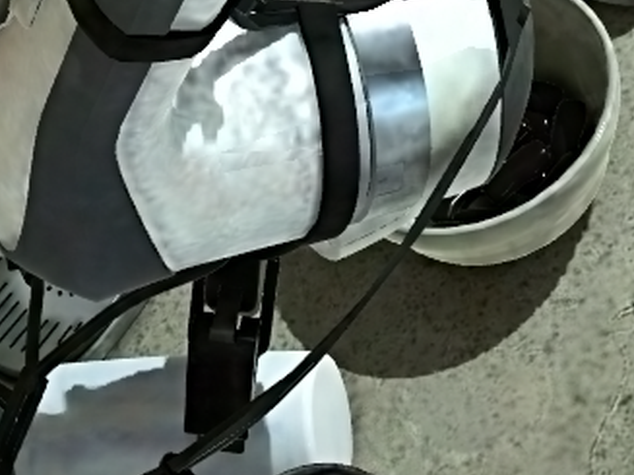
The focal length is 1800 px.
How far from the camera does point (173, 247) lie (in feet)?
1.769

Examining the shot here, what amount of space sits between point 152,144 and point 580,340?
1.391ft

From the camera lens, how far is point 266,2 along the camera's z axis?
0.520 meters

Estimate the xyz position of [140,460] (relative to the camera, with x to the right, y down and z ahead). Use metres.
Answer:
(-0.083, 0.105, 0.849)

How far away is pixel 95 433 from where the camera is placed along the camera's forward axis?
0.855m

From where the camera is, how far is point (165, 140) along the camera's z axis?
20.09 inches

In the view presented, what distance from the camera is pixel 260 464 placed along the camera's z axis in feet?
2.748

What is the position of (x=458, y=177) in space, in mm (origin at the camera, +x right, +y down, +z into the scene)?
(45, -19, 569)

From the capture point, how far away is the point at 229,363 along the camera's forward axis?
0.721 meters

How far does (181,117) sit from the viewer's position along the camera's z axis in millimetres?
515

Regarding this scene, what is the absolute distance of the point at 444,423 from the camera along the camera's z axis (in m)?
0.886

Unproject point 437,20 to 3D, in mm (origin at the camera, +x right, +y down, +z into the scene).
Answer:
(36, -66, 543)

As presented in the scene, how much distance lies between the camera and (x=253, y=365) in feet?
2.366

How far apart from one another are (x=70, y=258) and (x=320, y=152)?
8.1 cm

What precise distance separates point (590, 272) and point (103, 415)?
0.250 metres

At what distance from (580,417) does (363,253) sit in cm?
15.6
